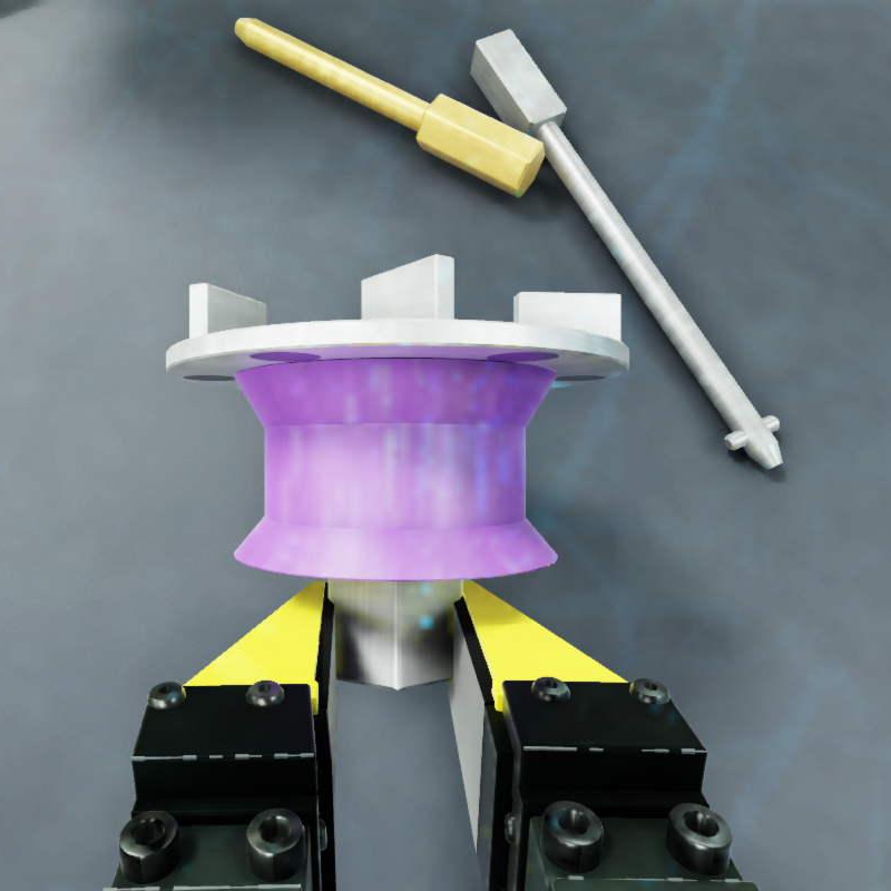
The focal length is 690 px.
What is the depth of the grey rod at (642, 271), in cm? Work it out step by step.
Physical size ≈ 14.2 cm
Edges: (482, 39), (776, 465)
Apparent size = √((776 - 482)² + (465 - 39)²) = 518 px
Distance from the camera = focal length × physical size / apparent size = 690 × 14.2 / 518 = 18.9 cm
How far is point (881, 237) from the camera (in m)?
0.19
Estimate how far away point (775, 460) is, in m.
0.16
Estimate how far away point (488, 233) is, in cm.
19.3
